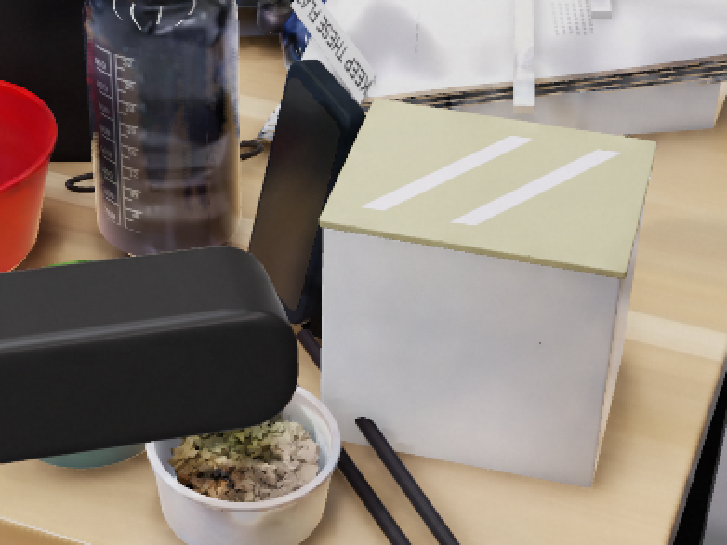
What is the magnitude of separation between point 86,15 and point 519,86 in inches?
11.55

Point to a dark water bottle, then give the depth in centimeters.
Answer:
[151, 144], 108.3 centimeters

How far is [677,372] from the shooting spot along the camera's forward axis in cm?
108.1

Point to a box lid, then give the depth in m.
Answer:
[595, 203], 0.952 m

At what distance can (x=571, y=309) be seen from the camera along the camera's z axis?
3.061 feet

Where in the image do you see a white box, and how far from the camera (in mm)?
(489, 333), 955 mm

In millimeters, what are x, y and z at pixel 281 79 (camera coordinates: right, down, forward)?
(-58, -138, 1316)

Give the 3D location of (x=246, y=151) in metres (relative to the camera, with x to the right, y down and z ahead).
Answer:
(-0.079, -0.081, 1.245)

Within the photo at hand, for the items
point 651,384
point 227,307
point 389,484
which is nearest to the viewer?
point 227,307

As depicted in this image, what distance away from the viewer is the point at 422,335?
3.173 feet

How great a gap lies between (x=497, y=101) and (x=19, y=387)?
34.70 inches

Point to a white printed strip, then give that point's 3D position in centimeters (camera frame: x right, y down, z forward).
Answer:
[328, 30], at (-2.4, -16.5, 125.9)

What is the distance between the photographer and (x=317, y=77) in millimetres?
1024

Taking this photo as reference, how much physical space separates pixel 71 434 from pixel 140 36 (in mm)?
676

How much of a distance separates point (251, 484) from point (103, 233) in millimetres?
266

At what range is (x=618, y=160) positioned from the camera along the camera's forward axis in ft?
3.223

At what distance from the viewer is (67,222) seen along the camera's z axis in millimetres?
1179

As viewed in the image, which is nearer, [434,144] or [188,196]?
[434,144]

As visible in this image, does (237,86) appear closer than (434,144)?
No

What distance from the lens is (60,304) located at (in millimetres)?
390

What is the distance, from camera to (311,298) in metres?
1.060
